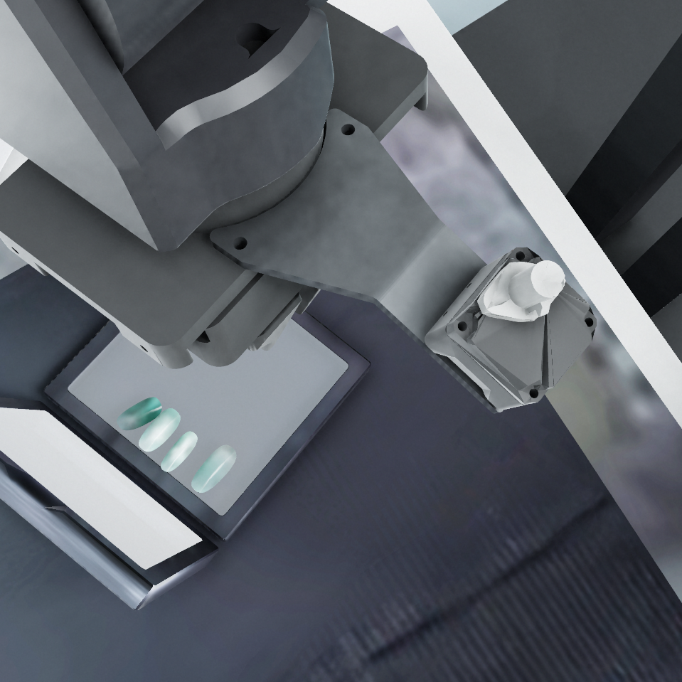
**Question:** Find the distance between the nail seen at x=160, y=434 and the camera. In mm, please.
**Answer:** 357 millimeters.

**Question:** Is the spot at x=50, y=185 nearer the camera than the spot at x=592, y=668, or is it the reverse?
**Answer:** The spot at x=50, y=185.

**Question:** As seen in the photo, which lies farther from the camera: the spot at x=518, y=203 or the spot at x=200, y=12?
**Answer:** The spot at x=518, y=203.

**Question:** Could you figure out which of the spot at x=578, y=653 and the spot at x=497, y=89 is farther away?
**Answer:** The spot at x=497, y=89.

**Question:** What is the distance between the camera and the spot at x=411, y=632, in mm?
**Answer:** 351 millimeters.

